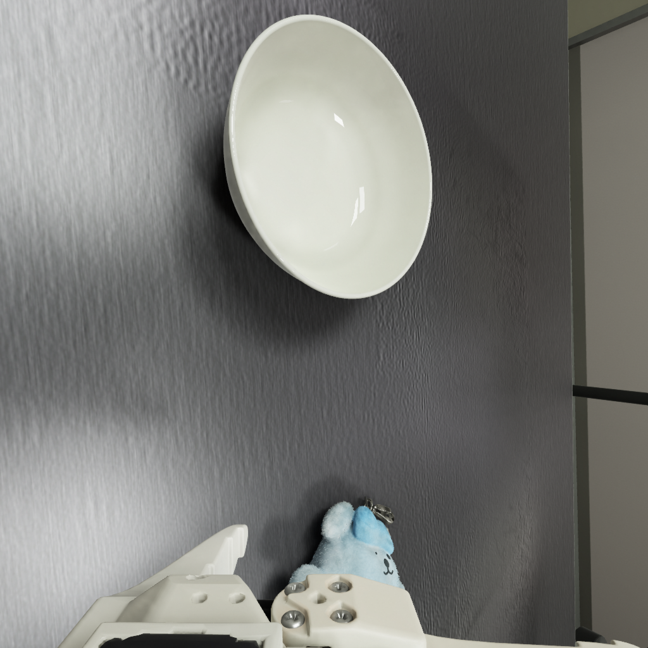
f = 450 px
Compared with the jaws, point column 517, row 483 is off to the right.
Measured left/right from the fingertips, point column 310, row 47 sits 0.3 in to the right.
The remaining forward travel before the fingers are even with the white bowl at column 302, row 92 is 2.9 in.
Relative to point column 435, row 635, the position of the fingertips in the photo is higher.
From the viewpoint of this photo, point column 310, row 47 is 8.9 in away.
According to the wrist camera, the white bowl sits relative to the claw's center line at 8.3 in up.
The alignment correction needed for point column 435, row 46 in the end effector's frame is 4.1 in to the right and 12.0 in up.
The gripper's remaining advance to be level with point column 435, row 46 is 7.2 in.
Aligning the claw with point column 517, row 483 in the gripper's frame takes 8.3 in to the right and 3.3 in down.
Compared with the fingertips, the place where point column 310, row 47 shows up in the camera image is higher.
